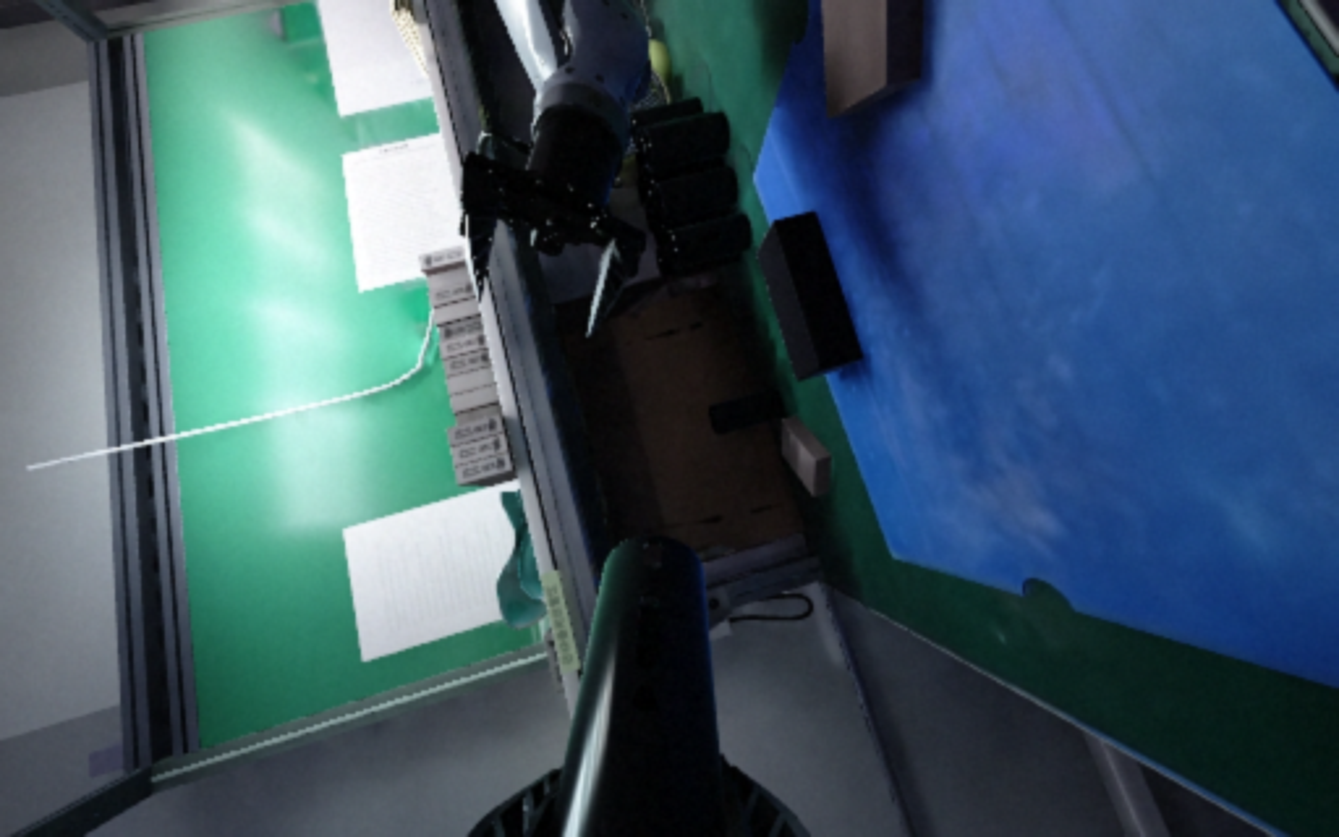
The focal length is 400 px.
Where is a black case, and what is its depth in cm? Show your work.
Location: (801, 252)
Edges: (782, 217), (831, 373)
Span in the image = √((831 − 782)² + (373 − 217)²) = 164 px
Actual span ≈ 16.1 cm
Distance from the camera = focal length × actual span ÷ span in the image = 400 × 16.1 ÷ 164 = 39.3 cm
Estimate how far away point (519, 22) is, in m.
0.337
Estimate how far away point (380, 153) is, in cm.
79.6
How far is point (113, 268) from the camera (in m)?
0.741
